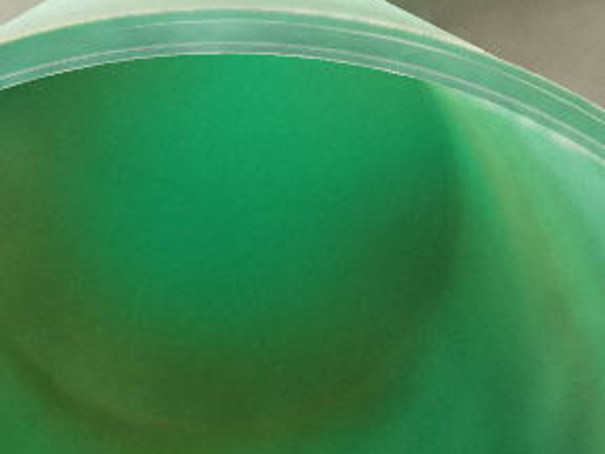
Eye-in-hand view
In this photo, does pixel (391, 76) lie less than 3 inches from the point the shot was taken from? no
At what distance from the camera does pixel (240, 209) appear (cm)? It's 16.2 centimetres away.
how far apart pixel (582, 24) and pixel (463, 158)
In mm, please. approx 42 millimetres
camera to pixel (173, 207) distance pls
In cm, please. It's about 16.2 centimetres away.
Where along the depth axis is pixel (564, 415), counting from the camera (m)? I'd estimate 0.130 metres.
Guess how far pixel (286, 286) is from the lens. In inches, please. Pixel (286, 286) sits about 6.5 inches away.
